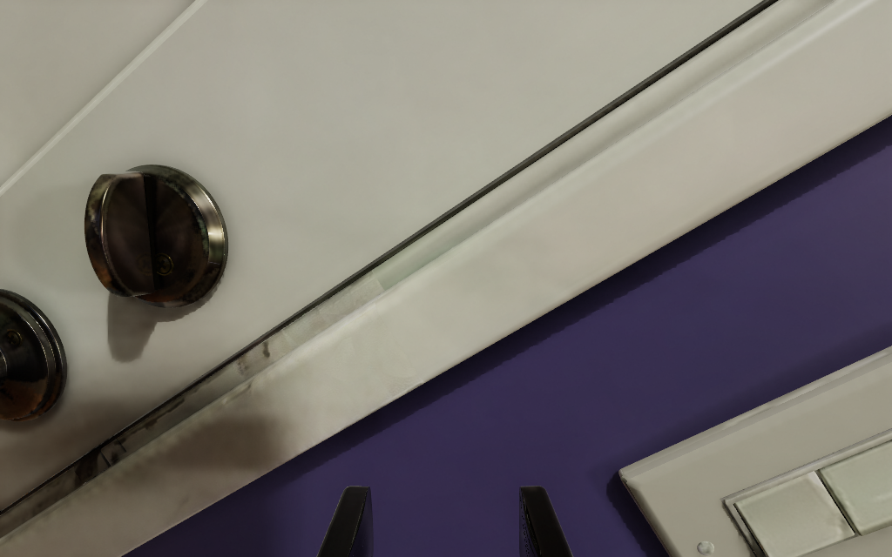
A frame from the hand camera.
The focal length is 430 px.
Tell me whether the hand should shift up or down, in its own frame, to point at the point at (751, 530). Down.
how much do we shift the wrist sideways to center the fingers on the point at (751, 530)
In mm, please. Right by 116 millimetres.
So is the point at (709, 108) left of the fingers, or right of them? Right.
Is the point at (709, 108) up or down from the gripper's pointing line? Up.
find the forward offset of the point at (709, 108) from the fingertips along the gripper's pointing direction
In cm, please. 2.7 centimetres.
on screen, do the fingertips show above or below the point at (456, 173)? Below.
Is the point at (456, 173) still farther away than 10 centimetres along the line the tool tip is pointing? No.
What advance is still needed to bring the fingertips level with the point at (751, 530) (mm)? 43 millimetres.
